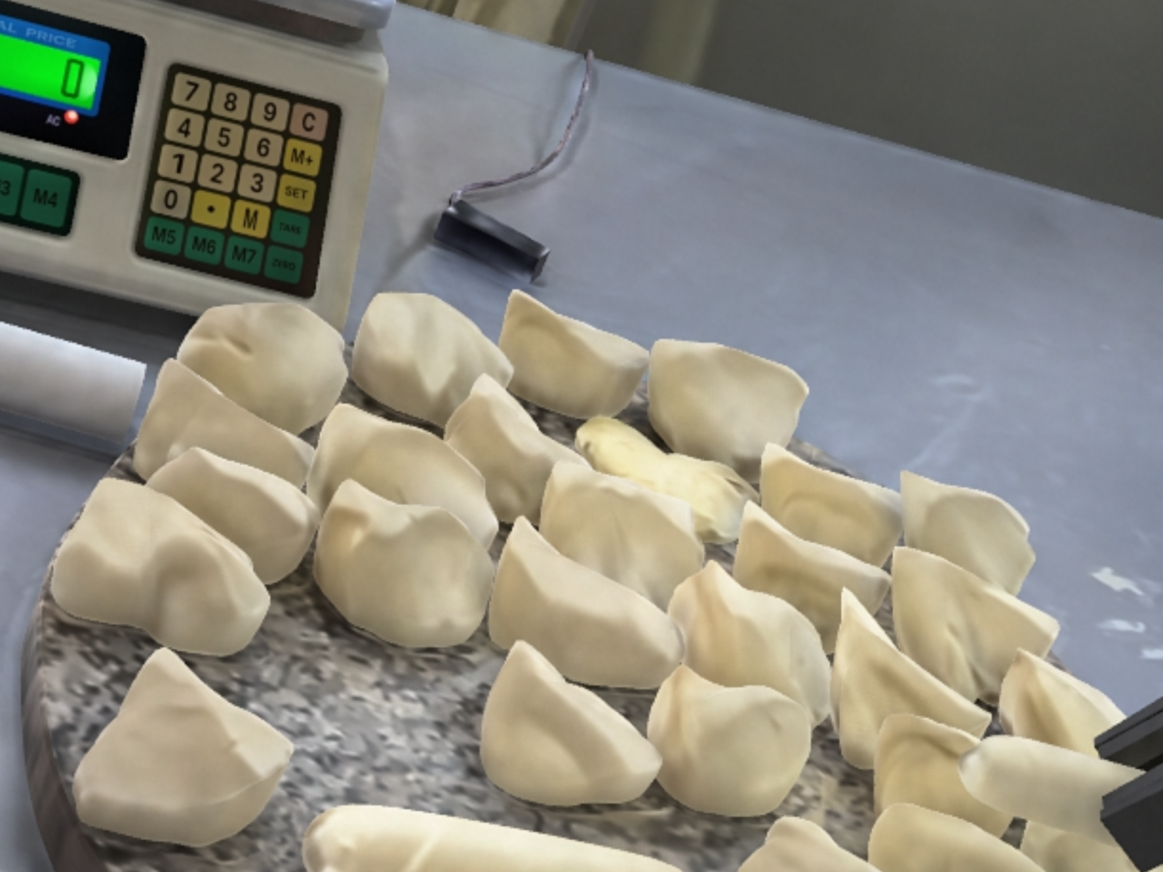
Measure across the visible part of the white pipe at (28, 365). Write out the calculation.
Physical size ≈ 2.7 cm
Opposite edges: (15, 413), (38, 333)
Apparent size = √((38 − 15)² + (413 − 333)²) = 83 px
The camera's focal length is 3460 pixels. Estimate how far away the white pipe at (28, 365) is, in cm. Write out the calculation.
Depth = focal length × physical size / apparent size = 3460 × 2.7 / 83 = 112.6 cm
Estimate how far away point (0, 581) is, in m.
1.043
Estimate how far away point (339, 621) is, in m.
1.063
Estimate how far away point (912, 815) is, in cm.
104.1
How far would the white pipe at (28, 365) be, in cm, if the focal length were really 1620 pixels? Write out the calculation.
Depth = focal length × physical size / apparent size = 1620 × 2.7 / 83 = 52.7 cm
